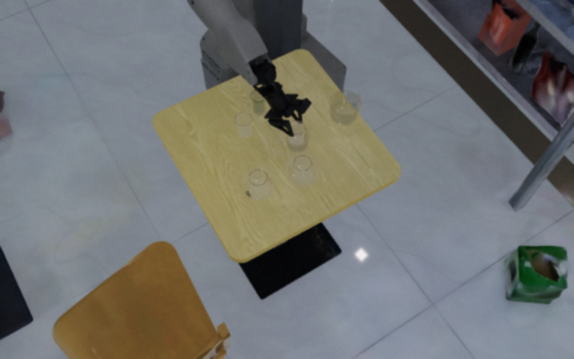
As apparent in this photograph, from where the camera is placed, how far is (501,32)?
2308mm

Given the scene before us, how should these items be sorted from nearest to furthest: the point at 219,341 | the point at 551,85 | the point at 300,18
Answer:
1. the point at 219,341
2. the point at 551,85
3. the point at 300,18

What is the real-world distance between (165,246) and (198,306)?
9.93 inches

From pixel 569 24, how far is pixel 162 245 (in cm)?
156.3

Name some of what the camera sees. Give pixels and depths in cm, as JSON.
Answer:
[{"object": "green carton", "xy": [537, 271], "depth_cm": 241.2}, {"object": "dark green bottle", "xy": [525, 41], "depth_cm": 222.4}]

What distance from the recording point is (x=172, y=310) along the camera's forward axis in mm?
2008

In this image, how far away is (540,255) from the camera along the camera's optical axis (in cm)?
240.3

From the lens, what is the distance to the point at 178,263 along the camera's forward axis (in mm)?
2090

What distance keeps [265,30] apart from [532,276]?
1.436m

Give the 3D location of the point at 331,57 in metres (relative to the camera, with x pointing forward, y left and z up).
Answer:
(2.777, -0.204, 0.558)

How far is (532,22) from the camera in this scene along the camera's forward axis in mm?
2488

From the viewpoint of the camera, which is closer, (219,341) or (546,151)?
(219,341)

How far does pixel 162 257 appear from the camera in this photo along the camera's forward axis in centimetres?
210.0

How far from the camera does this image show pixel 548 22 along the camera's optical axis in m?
2.020

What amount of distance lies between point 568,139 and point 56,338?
1887mm

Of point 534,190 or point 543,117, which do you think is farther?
point 534,190

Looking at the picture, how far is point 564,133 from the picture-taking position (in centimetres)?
217.4

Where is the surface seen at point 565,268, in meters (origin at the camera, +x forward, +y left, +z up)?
(2.351, -1.082, -0.347)
